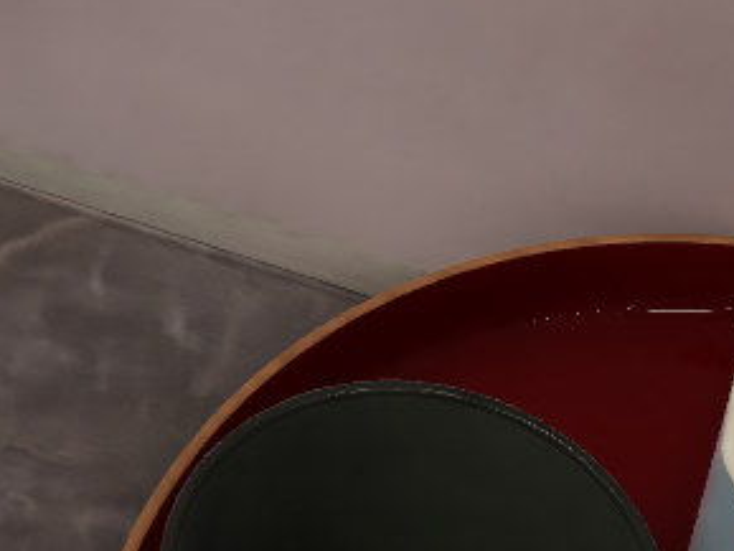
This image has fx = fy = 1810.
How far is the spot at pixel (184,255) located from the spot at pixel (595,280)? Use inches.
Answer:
4.5
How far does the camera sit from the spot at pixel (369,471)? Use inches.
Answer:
14.3
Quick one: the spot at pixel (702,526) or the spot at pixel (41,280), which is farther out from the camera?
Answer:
spot at pixel (41,280)
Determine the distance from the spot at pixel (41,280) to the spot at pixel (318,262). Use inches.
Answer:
3.1
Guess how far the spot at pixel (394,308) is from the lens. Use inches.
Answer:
17.9
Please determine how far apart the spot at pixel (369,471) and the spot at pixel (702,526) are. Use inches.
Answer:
2.8
